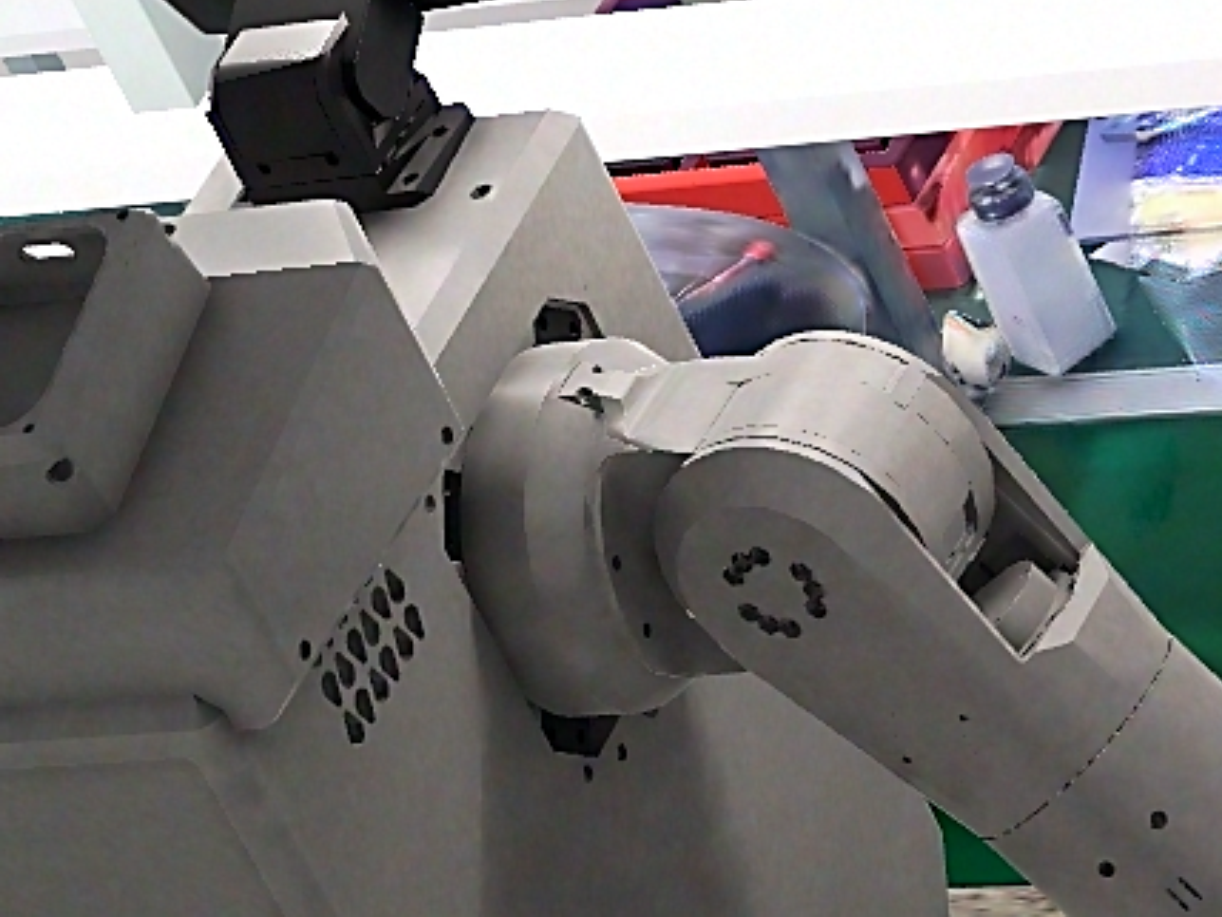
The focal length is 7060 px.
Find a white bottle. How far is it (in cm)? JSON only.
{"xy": [1058, 326], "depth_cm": 417.1}
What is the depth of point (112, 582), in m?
2.68
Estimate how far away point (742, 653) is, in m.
2.85
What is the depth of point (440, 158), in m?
2.94
